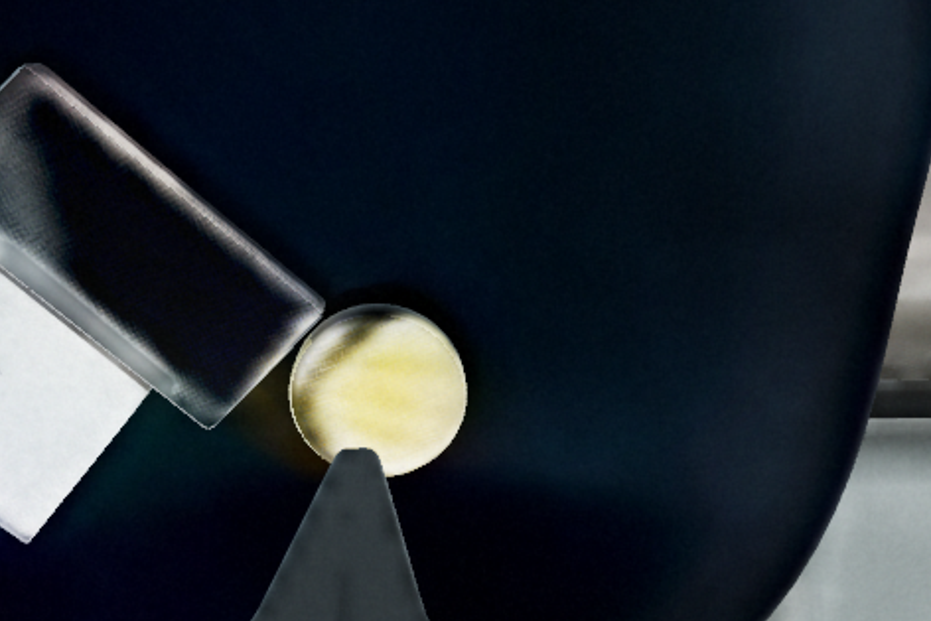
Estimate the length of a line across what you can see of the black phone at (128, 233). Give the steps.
True span ≈ 8.0 cm
Opposite edges: (61, 314), (177, 176)
Span in the image = √((177 - 61)² + (314 - 176)²) = 180 px
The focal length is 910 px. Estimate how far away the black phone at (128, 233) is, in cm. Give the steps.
Distance from the camera = focal length · true span / span in the image = 910 · 8.0 / 180 = 40.4 cm
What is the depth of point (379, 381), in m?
0.409
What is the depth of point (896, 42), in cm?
38.0
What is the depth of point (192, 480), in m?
0.449
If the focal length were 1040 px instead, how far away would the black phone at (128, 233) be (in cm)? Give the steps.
Distance from the camera = focal length · true span / span in the image = 1040 · 8.0 / 180 = 46.2 cm
